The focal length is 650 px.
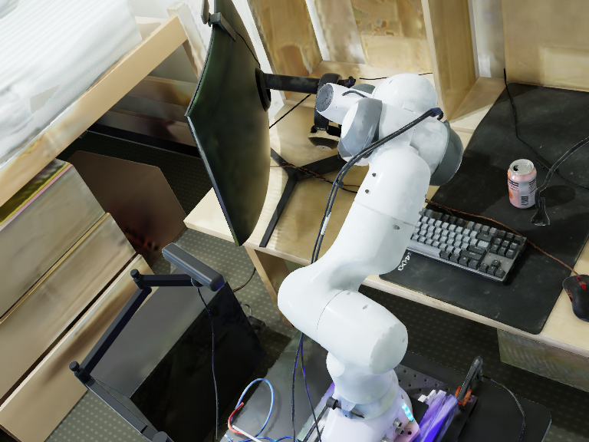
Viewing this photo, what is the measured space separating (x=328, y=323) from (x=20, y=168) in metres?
1.563

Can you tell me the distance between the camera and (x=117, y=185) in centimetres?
286.2

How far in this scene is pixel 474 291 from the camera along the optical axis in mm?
1483

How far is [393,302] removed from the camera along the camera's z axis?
2476mm

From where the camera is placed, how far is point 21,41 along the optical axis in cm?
238.3

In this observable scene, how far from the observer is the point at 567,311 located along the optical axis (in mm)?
1387

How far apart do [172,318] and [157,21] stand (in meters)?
1.273

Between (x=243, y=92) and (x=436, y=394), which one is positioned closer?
(x=436, y=394)

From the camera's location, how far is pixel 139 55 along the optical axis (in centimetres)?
248.8

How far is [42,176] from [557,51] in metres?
1.751

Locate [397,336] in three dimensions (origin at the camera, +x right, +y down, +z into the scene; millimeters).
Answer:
(160, 180, 1003)

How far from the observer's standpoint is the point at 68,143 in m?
2.328

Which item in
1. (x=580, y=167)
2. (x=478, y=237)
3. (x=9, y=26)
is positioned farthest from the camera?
(x=9, y=26)

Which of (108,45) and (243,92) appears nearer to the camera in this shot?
(243,92)

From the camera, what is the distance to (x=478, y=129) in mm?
1829

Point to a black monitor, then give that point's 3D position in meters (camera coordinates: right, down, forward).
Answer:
(231, 74), at (-0.148, -0.345, 1.525)

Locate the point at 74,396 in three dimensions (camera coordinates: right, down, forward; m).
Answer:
(-0.866, 0.689, 2.535)

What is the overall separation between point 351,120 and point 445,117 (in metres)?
0.861

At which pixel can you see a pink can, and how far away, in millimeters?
[523,169], 1542 millimeters
